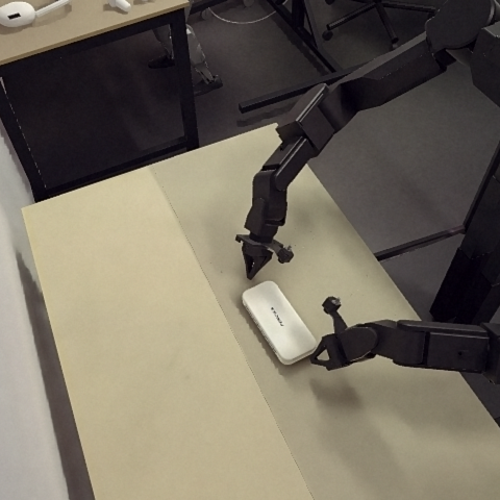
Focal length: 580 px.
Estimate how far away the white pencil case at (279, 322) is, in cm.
136.2
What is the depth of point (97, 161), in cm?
283.3
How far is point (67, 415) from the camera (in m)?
1.550
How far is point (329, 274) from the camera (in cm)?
138.0
